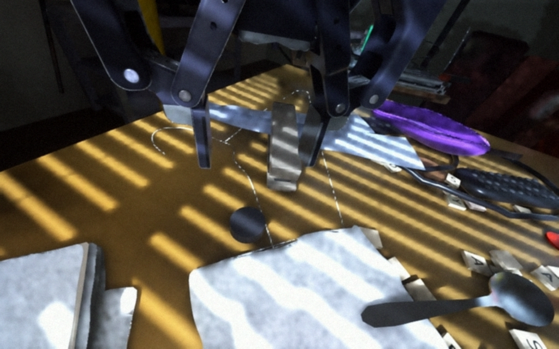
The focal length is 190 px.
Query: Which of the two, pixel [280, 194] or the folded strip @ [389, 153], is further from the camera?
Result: the folded strip @ [389, 153]
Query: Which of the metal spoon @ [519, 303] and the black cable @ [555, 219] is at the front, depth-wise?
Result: the metal spoon
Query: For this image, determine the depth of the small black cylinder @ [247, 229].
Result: ~16.2 cm
